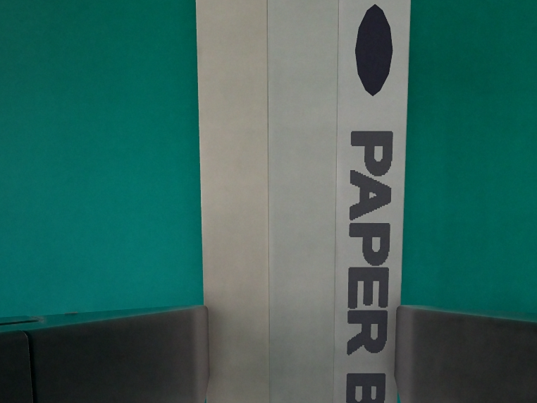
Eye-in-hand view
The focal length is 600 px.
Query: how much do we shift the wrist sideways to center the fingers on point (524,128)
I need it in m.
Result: Right: 0.05 m
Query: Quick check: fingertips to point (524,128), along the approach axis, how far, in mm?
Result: ~37 mm
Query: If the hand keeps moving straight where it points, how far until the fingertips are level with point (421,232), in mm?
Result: ~39 mm
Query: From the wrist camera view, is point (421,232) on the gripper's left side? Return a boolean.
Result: False
